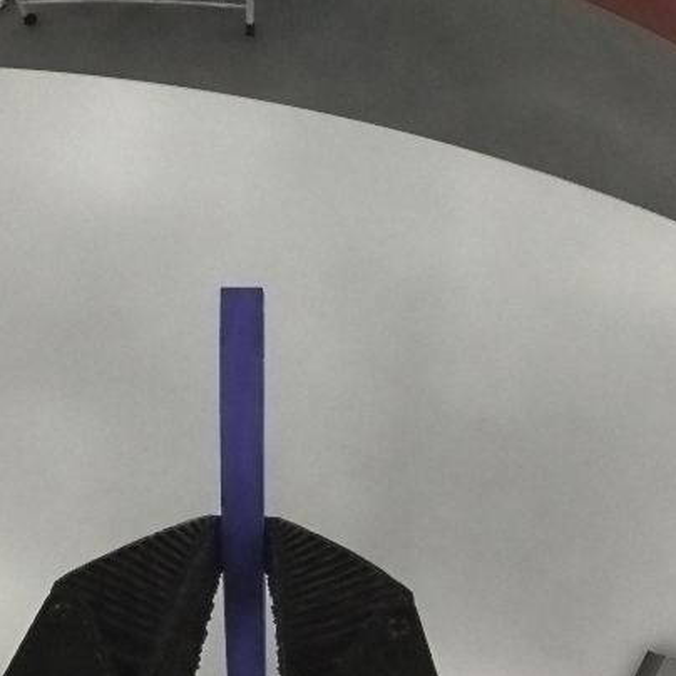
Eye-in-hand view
Query: Depth to the surface at (671, 335), please. Round it.
Result: ~0.26m
Query: For the surface at (146, 549) and the surface at (556, 221), which is farther from the camera?
Result: the surface at (556, 221)
Query: Where along the depth axis is the surface at (52, 604), counting from the camera? Round it.
Result: ~0.08m
Query: the depth at the surface at (12, 435)? Round it.
Result: ~0.19m
